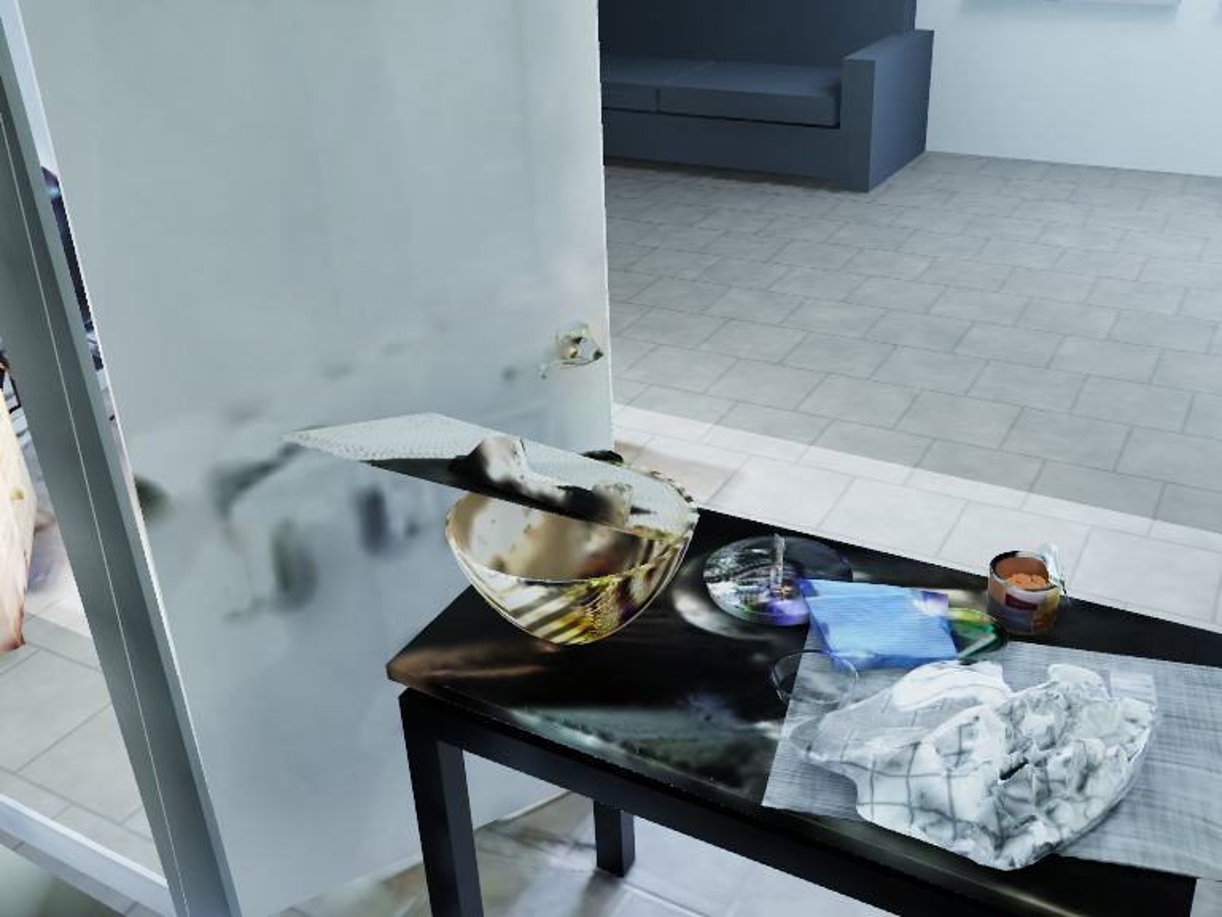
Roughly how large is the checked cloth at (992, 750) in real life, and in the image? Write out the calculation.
Actual span ≈ 27.0 cm
Edges: (861, 700), (1119, 799)
Span in the image = √((1119 − 861)² + (799 − 700)²) = 276 px
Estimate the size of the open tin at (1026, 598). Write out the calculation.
Actual span ≈ 10.6 cm
Edges: (1015, 551), (1036, 635)
Span in the image = √((1036 − 1015)² + (635 − 551)²) = 87 px
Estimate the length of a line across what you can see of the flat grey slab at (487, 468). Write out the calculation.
Actual span ≈ 8.3 cm
Edges: (481, 494), (498, 431)
Span in the image = √((498 − 481)² + (494 − 431)²) = 65 px
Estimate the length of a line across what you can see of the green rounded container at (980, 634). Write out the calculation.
Actual span ≈ 6.7 cm
Edges: (950, 633), (1008, 636)
Span in the image = √((1008 − 950)² + (636 − 633)²) = 58 px
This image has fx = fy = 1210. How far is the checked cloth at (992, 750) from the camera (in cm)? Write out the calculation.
Distance from the camera = focal length × actual span / span in the image = 1210 × 27.0 / 276 = 118.4 cm
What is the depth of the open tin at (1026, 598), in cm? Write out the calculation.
Distance from the camera = focal length × actual span / span in the image = 1210 × 10.6 / 87 = 147.4 cm
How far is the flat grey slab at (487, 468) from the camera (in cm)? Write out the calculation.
Distance from the camera = focal length × actual span / span in the image = 1210 × 8.3 / 65 = 154.5 cm
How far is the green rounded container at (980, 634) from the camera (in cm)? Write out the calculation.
Distance from the camera = focal length × actual span / span in the image = 1210 × 6.7 / 58 = 139.8 cm
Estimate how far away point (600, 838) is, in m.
2.085
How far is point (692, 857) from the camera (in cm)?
213.5
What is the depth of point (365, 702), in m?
1.976
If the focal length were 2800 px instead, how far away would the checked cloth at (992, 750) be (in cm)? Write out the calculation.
Distance from the camera = focal length × actual span / span in the image = 2800 × 27.0 / 276 = 273.9 cm
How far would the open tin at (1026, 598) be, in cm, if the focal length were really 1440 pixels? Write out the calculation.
Distance from the camera = focal length × actual span / span in the image = 1440 × 10.6 / 87 = 175.4 cm
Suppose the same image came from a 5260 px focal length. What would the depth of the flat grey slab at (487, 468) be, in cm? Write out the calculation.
Distance from the camera = focal length × actual span / span in the image = 5260 × 8.3 / 65 = 671.7 cm
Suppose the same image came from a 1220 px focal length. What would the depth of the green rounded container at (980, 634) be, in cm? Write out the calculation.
Distance from the camera = focal length × actual span / span in the image = 1220 × 6.7 / 58 = 140.9 cm
